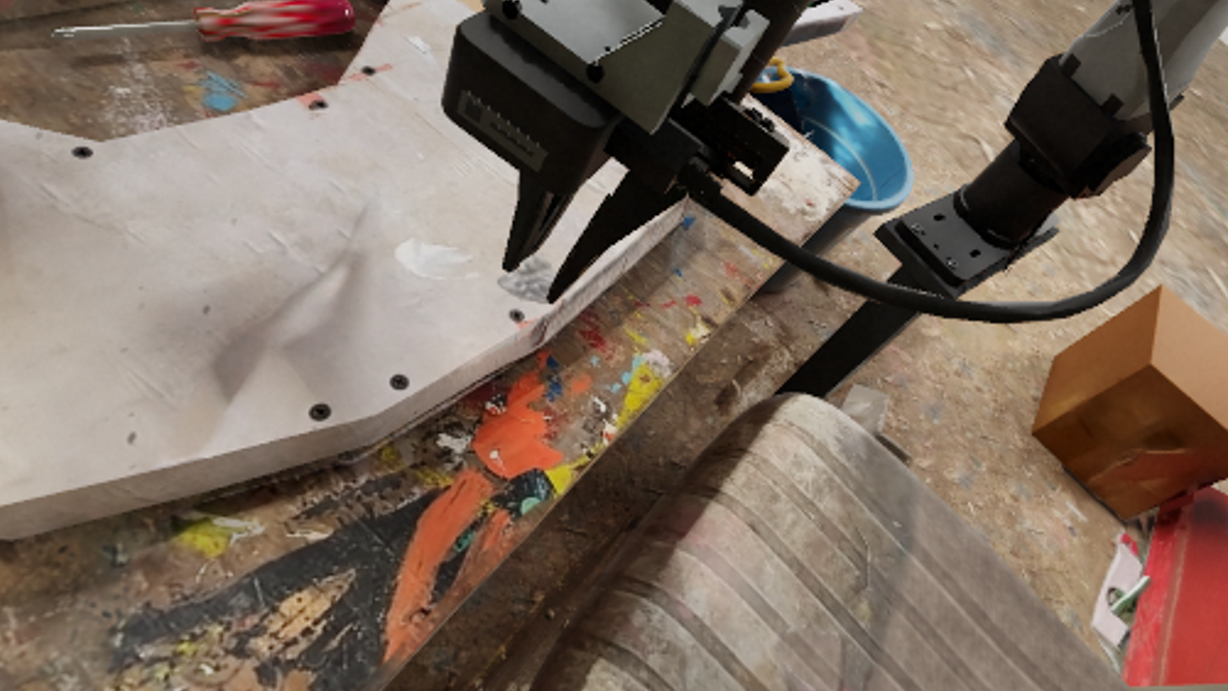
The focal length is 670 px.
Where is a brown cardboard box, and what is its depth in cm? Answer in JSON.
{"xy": [1153, 388], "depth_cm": 108.9}
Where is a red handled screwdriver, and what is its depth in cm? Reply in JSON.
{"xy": [261, 23], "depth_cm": 42.1}
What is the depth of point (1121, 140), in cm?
45.2
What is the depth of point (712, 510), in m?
0.47
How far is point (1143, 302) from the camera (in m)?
1.24
